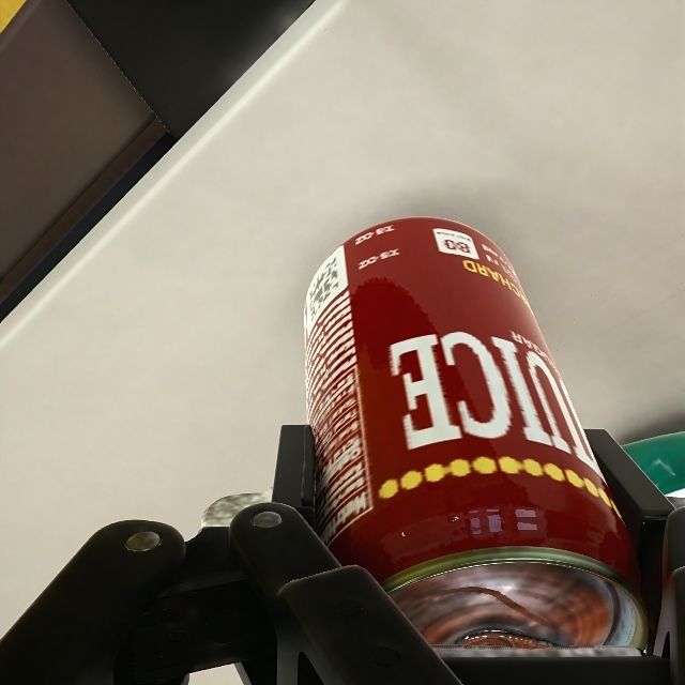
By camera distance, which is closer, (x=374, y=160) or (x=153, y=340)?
(x=374, y=160)

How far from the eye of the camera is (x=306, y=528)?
11.7 centimetres

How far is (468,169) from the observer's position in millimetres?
211

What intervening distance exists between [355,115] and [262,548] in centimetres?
12.7

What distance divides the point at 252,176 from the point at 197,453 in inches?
4.28

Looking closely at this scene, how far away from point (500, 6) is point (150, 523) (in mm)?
145

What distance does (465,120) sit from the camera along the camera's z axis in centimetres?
20.2

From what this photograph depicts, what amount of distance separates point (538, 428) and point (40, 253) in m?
0.216

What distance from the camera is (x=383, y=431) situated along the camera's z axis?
134 mm

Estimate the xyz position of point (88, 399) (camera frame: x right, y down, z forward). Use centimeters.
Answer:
(-8.5, 1.9, 25.7)

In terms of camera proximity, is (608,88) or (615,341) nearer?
(608,88)

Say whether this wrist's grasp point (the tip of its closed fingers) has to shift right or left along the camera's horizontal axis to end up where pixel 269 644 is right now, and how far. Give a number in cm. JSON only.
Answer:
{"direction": "left", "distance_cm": 3.3}

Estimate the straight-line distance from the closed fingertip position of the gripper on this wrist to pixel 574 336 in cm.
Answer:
9.6

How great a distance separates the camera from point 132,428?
0.265 meters

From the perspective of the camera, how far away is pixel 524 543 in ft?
0.372

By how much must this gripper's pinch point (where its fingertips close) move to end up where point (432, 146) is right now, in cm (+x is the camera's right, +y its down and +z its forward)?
(0.3, -7.9, 3.5)

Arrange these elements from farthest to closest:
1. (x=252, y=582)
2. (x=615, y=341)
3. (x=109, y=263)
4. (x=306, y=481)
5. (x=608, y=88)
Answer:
(x=615, y=341) > (x=109, y=263) > (x=608, y=88) > (x=306, y=481) > (x=252, y=582)

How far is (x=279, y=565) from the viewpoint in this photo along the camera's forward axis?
4.23 inches

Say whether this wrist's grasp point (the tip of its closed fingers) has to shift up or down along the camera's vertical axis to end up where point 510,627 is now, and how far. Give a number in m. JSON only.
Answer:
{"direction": "down", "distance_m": 0.020}

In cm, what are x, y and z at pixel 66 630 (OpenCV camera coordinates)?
(-3.3, 3.5, 9.3)

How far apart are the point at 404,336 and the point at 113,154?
0.143 meters

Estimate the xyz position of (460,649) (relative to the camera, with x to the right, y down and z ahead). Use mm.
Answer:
(15, 39, 97)

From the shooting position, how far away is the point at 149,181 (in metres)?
0.222

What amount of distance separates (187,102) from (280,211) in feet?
0.148

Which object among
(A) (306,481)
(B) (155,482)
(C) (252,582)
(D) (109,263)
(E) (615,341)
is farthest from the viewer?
(B) (155,482)

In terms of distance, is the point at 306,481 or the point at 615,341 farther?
the point at 615,341

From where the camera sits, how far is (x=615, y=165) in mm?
211
